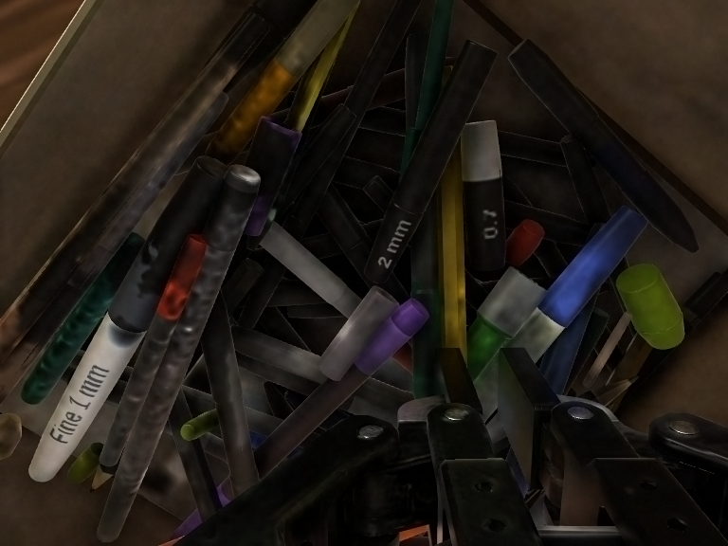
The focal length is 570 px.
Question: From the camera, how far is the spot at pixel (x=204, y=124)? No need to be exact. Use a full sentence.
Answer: The z-distance from the camera to the spot at pixel (x=204, y=124) is 14cm.

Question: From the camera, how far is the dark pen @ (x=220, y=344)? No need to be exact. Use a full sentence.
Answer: The z-distance from the camera to the dark pen @ (x=220, y=344) is 16cm.

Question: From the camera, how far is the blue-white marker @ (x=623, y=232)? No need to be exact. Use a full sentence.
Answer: The z-distance from the camera to the blue-white marker @ (x=623, y=232) is 16cm.

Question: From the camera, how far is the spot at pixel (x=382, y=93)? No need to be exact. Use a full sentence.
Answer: The z-distance from the camera to the spot at pixel (x=382, y=93) is 18cm.

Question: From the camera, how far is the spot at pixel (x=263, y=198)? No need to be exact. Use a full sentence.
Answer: The z-distance from the camera to the spot at pixel (x=263, y=198) is 15cm.

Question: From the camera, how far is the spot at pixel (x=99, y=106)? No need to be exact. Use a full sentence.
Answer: The z-distance from the camera to the spot at pixel (x=99, y=106) is 12cm.

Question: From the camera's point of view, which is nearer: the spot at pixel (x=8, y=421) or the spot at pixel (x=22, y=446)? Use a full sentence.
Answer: In this photo, of the spot at pixel (x=8, y=421) and the spot at pixel (x=22, y=446), the one closer to the camera is the spot at pixel (x=8, y=421).

